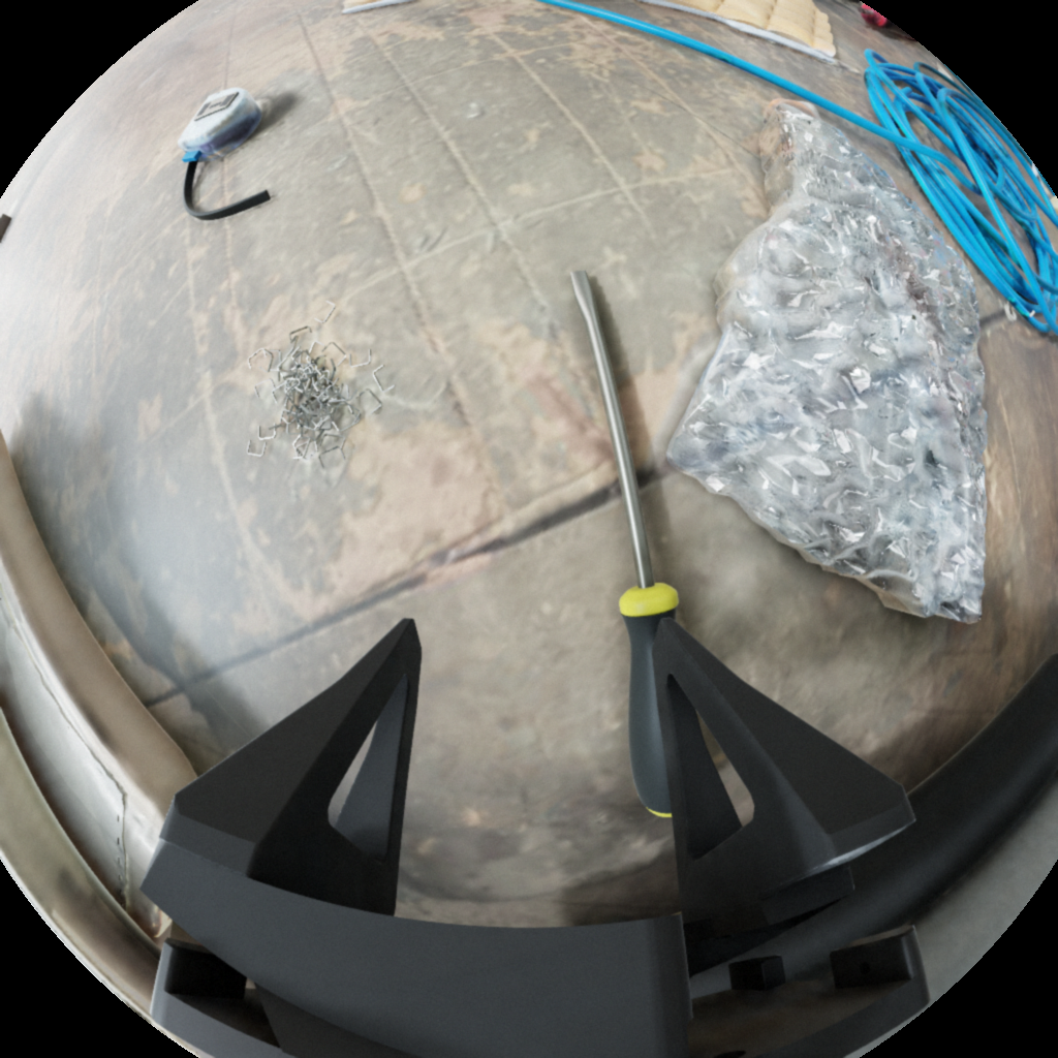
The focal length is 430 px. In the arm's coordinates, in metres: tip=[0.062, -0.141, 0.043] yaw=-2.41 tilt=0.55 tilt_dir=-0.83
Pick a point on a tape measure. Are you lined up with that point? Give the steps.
Tape measure: at (256, 200)
Where the gripper would land: (535, 585)
Error right in the picture: about -0.175 m
Error up in the picture: about 0.235 m
Picture right, in the arm's axes = (cos(yaw), sin(yaw)) = (cos(-2.41), sin(-2.41)) = (-0.744, -0.668)
Picture up, in the arm's axes = (-sin(yaw), cos(yaw)) = (0.668, -0.744)
Move = error right * picture right + error up * picture up = -0.175 * (-0.744, -0.668) + 0.235 * (0.668, -0.744) = (0.287, -0.058) m
Goal = tip + move = (0.062, -0.141) + (0.287, -0.058) = (0.349, -0.199) m
Length of the move = sqrt(0.287^2 + (-0.058)^2) = 0.293 m
Lined up (within 0.02 m)? 0.293 >= 0.02, so no
